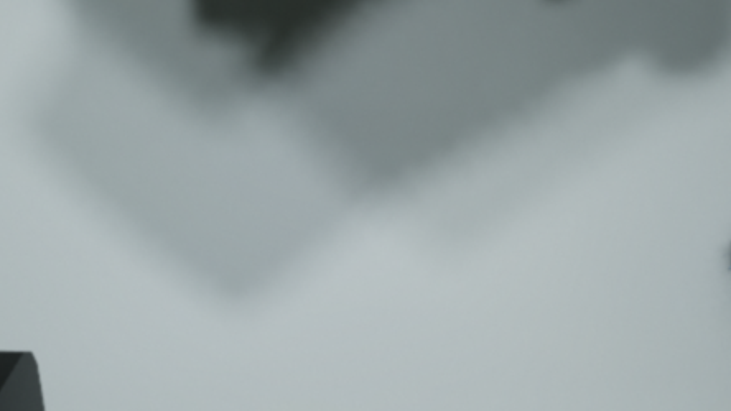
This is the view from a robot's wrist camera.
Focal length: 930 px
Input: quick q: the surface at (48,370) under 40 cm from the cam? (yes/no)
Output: Yes
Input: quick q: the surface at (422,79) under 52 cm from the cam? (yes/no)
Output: Yes
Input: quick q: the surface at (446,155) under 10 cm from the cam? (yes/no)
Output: No
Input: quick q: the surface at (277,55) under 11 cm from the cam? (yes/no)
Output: No
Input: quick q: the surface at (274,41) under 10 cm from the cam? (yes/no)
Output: No
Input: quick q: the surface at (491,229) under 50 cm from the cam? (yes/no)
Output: Yes
